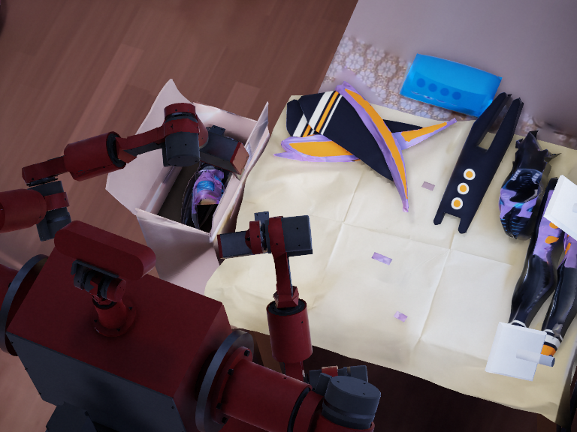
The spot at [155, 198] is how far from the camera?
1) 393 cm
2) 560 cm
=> 1)
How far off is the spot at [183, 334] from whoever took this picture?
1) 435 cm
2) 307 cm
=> 2)
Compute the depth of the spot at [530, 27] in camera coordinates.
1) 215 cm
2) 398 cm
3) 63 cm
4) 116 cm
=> 2)
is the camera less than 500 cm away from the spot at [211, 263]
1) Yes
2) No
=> 1)
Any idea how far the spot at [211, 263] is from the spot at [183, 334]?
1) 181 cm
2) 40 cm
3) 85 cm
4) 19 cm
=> 3)
